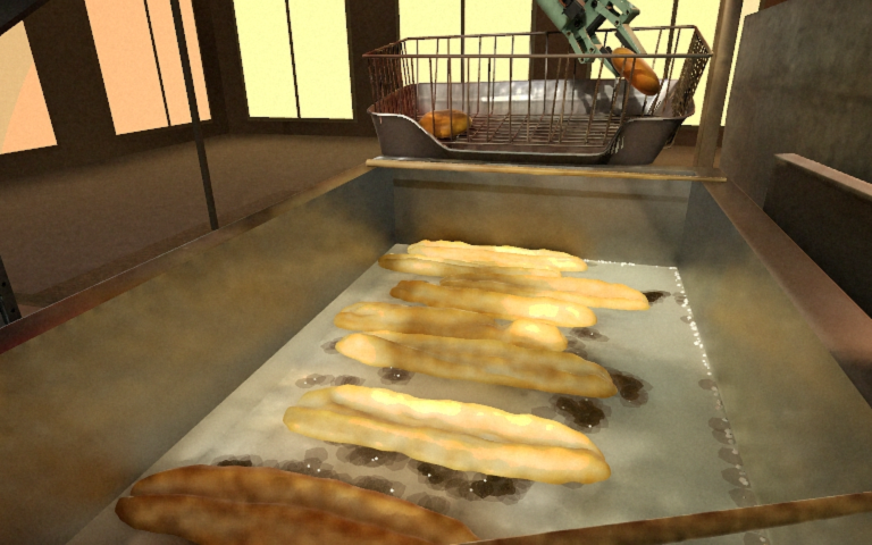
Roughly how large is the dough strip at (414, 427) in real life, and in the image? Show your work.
Actual size ≈ 26.6 cm
Endpoints: (288, 407), (605, 459)
Size in pixels = √((605 − 288)² + (459 − 407)²) = 321 px
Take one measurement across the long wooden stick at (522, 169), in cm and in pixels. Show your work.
Actual size ≈ 48.8 cm
Endpoints: (365, 162), (726, 180)
Size in pixels = √((726 − 365)² + (180 − 162)²) = 361 px
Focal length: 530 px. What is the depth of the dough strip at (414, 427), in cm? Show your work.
Distance from the camera = focal length × actual size / size in pixels = 530 × 26.6 / 321 = 43.9 cm
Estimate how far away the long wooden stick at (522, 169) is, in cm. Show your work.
Distance from the camera = focal length × actual size / size in pixels = 530 × 48.8 / 361 = 71.6 cm
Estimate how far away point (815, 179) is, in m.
0.457
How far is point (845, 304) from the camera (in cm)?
34.3
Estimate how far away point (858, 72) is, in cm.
48.5
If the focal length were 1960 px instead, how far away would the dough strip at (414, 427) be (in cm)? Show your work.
Distance from the camera = focal length × actual size / size in pixels = 1960 × 26.6 / 321 = 162.4 cm
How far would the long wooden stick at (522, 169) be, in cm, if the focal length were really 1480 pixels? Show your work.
Distance from the camera = focal length × actual size / size in pixels = 1480 × 48.8 / 361 = 200.1 cm
